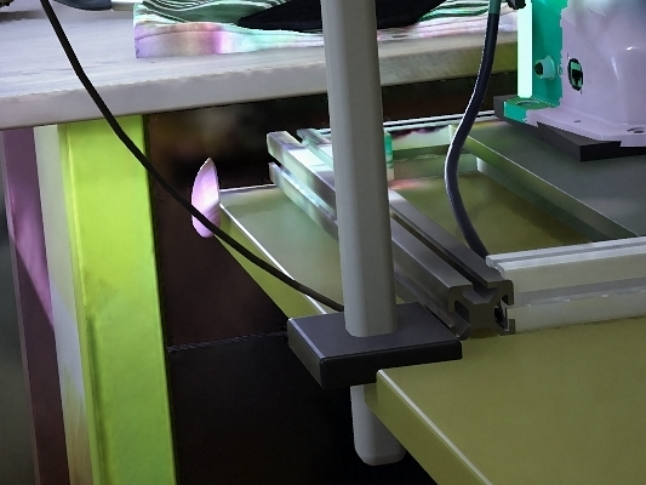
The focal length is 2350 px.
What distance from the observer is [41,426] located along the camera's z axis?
2.440m

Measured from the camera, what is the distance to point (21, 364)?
101.03 inches

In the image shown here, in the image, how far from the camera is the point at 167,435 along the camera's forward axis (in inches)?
74.84

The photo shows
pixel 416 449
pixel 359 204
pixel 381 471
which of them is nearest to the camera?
pixel 416 449

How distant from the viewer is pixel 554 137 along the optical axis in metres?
1.646

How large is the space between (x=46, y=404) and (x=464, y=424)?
1.322 metres

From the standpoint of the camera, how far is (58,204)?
223.0 centimetres

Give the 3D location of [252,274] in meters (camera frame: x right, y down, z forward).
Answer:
(-0.048, 0.022, 1.618)

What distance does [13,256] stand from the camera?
2.421 meters

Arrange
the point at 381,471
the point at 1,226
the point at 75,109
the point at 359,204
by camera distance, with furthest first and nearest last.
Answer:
the point at 1,226
the point at 381,471
the point at 75,109
the point at 359,204

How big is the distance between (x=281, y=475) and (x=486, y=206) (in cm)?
38.0

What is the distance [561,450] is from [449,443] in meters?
0.057

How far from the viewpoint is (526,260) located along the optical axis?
1.335m

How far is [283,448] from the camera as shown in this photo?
1933 millimetres

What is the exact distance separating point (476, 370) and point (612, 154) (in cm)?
38.1

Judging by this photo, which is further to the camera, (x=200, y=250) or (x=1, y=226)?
(x=1, y=226)

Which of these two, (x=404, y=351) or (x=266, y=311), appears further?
(x=266, y=311)

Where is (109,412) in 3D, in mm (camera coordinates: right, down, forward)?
(-171, 137, 1885)

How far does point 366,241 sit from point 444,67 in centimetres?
59.5

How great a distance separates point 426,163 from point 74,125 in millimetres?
279

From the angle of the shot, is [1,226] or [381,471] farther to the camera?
[1,226]

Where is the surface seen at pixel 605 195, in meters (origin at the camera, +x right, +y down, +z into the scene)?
(0.179, -0.030, 1.486)

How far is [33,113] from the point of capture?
5.878 ft
